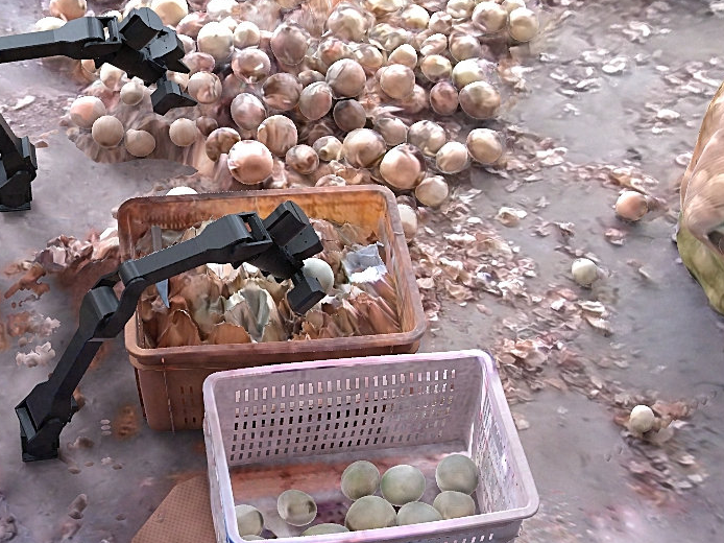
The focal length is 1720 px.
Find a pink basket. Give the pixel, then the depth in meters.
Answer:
(290, 388), 3.011 meters

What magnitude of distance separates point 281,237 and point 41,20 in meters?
1.124

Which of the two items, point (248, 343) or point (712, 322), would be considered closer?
point (248, 343)

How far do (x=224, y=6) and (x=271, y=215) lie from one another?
99.4 centimetres

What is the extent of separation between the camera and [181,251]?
2.908m

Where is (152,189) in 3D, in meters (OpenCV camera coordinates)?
(-0.438, -0.171, 3.588)

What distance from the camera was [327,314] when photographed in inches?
123.92

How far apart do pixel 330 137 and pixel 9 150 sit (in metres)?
0.674

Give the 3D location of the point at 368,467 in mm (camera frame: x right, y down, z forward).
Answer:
(12, 354, 3108)

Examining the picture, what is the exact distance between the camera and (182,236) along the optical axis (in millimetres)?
3245

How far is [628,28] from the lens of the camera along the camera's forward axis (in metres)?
4.055

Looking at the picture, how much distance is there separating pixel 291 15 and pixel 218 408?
114.3cm

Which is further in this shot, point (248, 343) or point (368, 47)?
point (368, 47)

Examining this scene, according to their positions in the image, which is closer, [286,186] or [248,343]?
[248,343]

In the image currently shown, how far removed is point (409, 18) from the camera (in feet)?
12.834

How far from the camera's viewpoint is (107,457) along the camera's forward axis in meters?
3.157

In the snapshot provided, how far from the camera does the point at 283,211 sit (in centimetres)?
293.8

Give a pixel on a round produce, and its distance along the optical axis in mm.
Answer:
[464, 471], 3120 mm

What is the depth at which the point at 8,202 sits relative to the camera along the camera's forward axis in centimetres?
348.9
